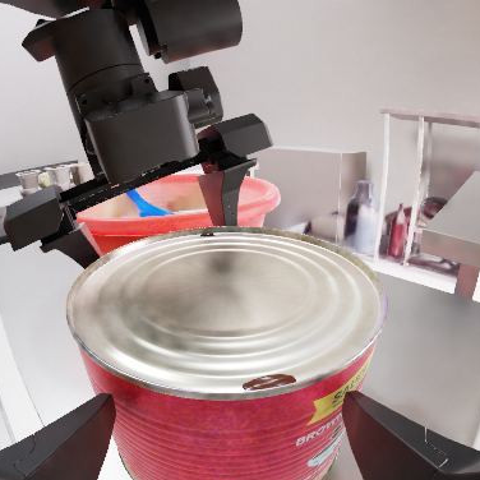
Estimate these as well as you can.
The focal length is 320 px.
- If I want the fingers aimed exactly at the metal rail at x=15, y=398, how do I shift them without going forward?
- Left: 7.2 inches / down: 3.8 inches
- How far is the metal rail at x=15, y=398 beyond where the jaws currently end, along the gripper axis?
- ~4.0 inches
